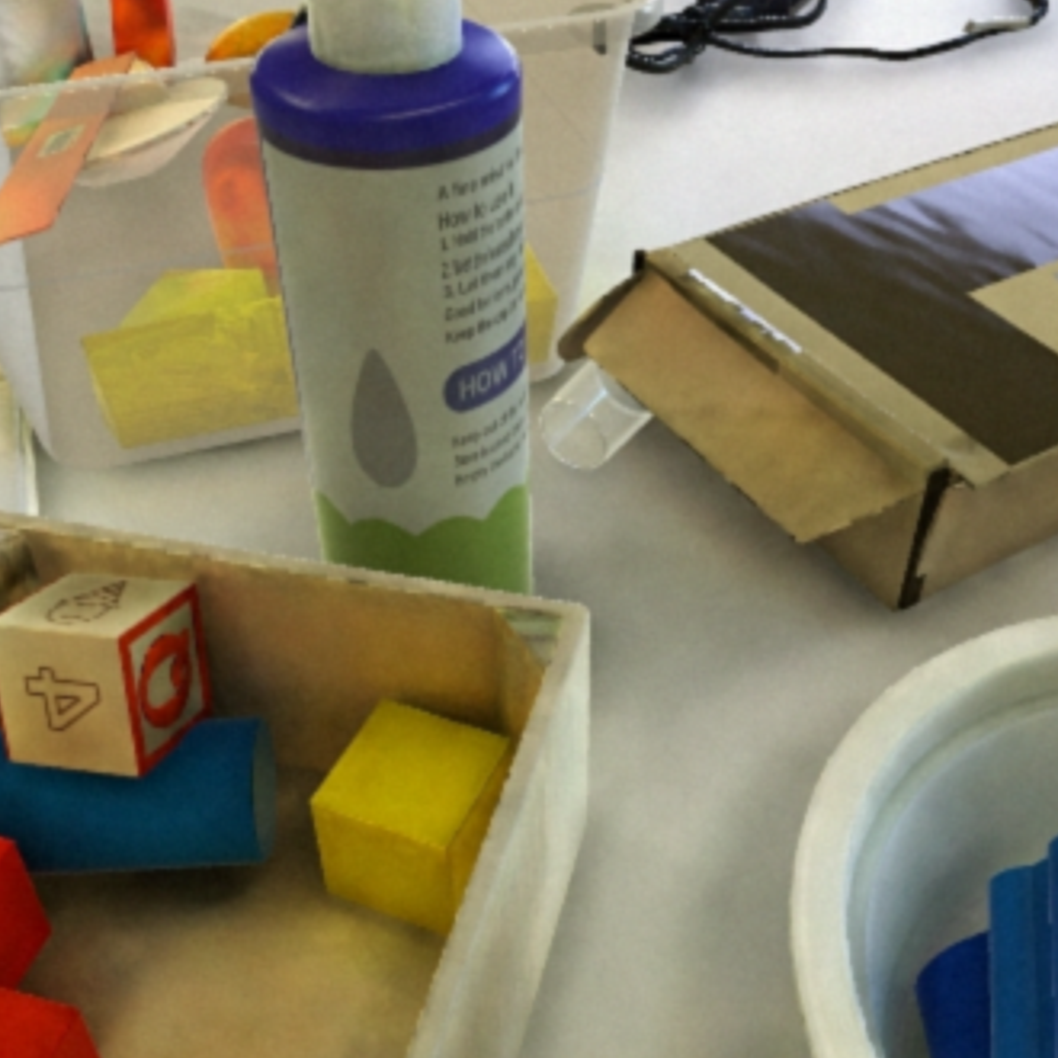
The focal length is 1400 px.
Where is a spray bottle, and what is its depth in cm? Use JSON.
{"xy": [399, 216], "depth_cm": 25.2}
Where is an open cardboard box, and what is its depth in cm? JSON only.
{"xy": [957, 293], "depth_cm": 38.0}
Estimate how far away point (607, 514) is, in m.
0.379
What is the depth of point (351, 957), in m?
0.271
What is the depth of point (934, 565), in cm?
34.3
